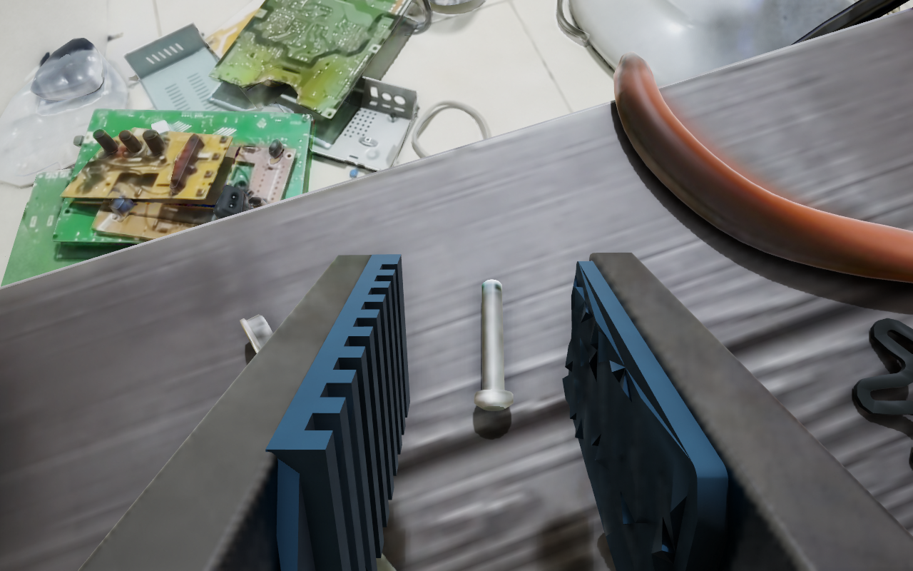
Question: Pixel <570, 185>: how do the jaws need to move on all three axes to get there in cm? Reply in plain English.
Answer: To touch pixel <570, 185>, the robot must shift its gripper 2.1 cm to the right, 1.1 cm up and 5.2 cm forward.

Question: Does the hand have to go higher or lower in its camera image to point at the bolt? Reply in plain English.
Answer: Seen from the hand camera, aiming at the bolt calls for a shift down.

Question: What is the full left/right, up/down, forward/back move of the jaws toward the red handled cutting pliers in cm? Reply in plain English.
Answer: Using the gripper's own axes, the move from the fingertips to the red handled cutting pliers is 6.6 cm to the right, 0.5 cm up and 3.3 cm forward.

Question: What is the lateral distance, with direction, from the gripper tips to the black star shaped ring at pixel <883, 324> in cm? Reply in plain English.
Answer: With respect to the gripper tips, the lateral displacement of the black star shaped ring at pixel <883, 324> is 7.9 cm to the right.

Question: How much distance separates the camera from the bolt in cm? Reply in plain English.
Answer: The camera is separated from the bolt by 9.9 cm.

Question: Looking at the wrist feed, should the fingers be moved up or down to point at pixel <807, 168>? Reply in plain English.
Answer: In the wrist camera image, pointing straight at pixel <807, 168> requires the gripper to move up.

Question: how much do we shift the wrist sideways to center the fingers on the bolt
[cm] Reply in plain English.
Answer: The horizontal offset in the image from the tool tip to the bolt is 0.2 cm to the right.

Question: Give the along-axis distance from the fingertip plane to the black star shaped ring at pixel <883, 324>. [cm] Reply in plain English.
Answer: Looking down the gripper's axis, the fingertips are behind the black star shaped ring at pixel <883, 324> by 2.6 cm.

